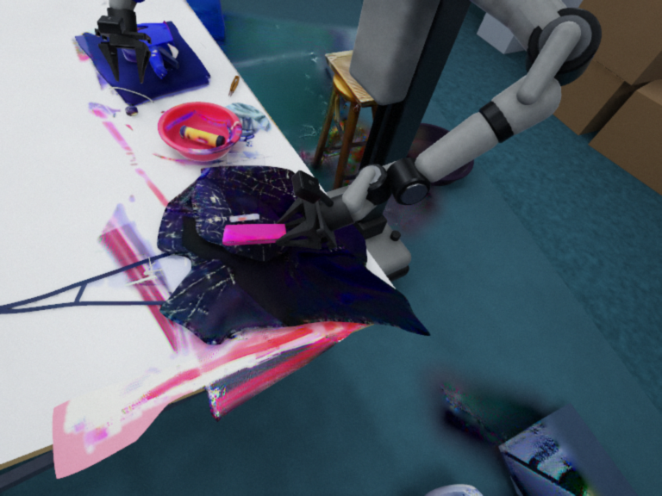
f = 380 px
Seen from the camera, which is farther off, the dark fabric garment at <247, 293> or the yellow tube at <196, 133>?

the yellow tube

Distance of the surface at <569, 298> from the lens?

1810 mm

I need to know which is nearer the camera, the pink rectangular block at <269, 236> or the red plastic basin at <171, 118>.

the pink rectangular block

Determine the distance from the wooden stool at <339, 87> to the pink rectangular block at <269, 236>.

1058 mm

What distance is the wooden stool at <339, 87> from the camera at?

1518 mm

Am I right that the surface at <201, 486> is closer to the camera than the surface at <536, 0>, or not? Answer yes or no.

no

